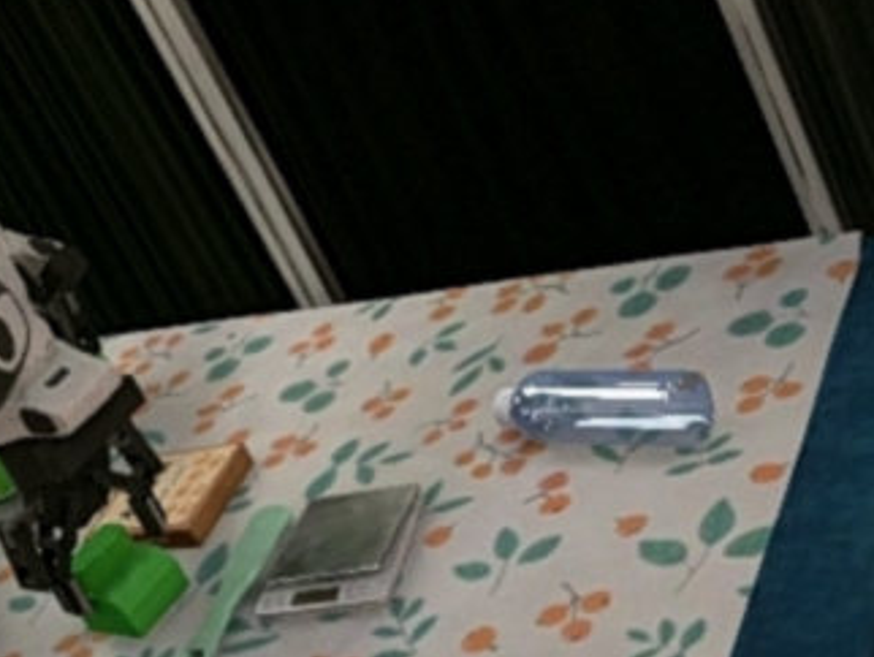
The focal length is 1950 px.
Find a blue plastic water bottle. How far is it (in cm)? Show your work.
Location: (660, 414)
Edges: (510, 408), (713, 408)
Apparent size = 713 - 510 = 203 px
Physical size ~ 15.9 cm
Depth = focal length * physical size / apparent size = 1950 * 15.9 / 203 = 152.7 cm
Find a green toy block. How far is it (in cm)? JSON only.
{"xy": [123, 587], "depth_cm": 149.6}
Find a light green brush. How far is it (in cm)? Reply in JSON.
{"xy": [270, 519], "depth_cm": 151.7}
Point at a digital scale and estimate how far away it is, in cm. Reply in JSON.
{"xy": [351, 547], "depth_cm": 144.9}
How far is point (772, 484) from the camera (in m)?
1.339
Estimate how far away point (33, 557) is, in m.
1.450
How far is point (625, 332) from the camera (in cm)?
160.0
